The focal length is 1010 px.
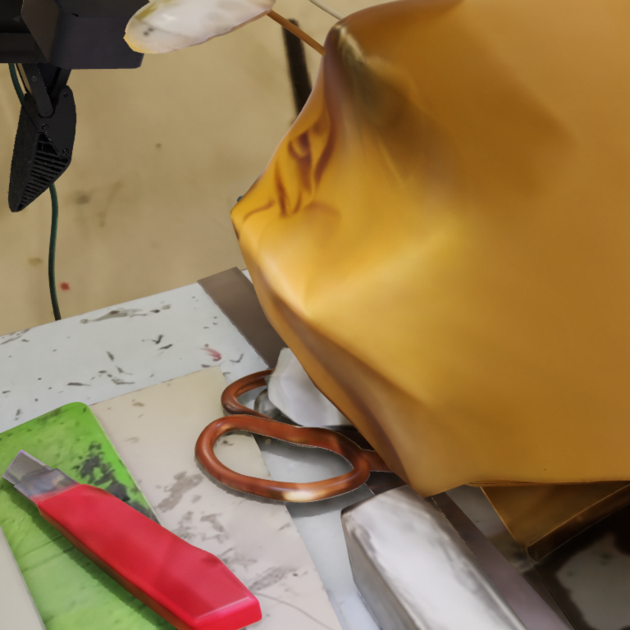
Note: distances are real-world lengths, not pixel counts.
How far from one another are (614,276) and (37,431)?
0.329 meters

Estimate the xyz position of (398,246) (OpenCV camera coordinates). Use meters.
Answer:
(0.030, -0.025, 0.364)

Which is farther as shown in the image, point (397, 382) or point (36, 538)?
point (36, 538)

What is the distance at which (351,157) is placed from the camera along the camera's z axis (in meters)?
0.393

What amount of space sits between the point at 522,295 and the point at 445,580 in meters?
0.123

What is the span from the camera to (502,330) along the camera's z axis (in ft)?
1.163

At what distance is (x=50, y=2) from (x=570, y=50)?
22.4 cm

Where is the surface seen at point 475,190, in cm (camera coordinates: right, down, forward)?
(5.5, -4.3, 34.9)

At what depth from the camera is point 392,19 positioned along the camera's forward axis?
1.187ft

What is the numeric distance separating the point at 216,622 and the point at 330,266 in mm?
153

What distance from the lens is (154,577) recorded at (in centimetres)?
43.1

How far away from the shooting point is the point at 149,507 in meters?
0.488

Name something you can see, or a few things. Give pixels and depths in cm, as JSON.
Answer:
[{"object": "red utility knife", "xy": [176, 594], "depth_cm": 42.2}, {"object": "brown handled scissors", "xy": [334, 440], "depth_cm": 51.3}]

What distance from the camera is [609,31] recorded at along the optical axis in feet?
1.126

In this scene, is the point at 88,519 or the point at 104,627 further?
the point at 88,519

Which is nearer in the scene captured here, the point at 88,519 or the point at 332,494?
the point at 88,519

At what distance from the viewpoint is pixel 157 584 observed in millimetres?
428

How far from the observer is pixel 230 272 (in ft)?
2.322
